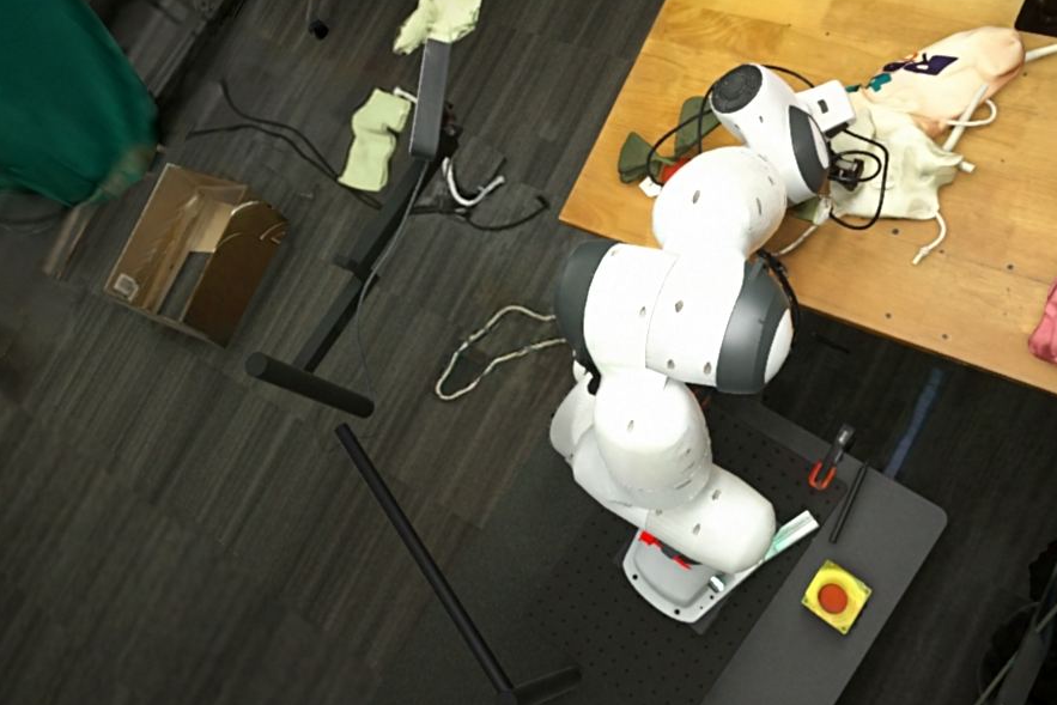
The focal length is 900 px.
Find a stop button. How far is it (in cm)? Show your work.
Pixel: (843, 606)
Endpoints: (822, 617), (850, 574)
Apparent size = sqrt((850 - 822)^2 + (617 - 574)^2) = 51 px
True size ≈ 7.2 cm
Distance from the camera = focal length * true size / apparent size = 900 * 7.2 / 51 = 127.1 cm
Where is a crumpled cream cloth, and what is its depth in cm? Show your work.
Pixel: (893, 102)
Endpoints: (872, 118), (1024, 50)
Apparent size = sqrt((1024 - 872)^2 + (118 - 50)^2) = 167 px
True size ≈ 23.4 cm
Distance from the camera = focal length * true size / apparent size = 900 * 23.4 / 167 = 126.1 cm
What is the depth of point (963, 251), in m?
1.291
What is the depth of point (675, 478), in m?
0.860
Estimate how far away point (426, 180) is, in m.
1.266
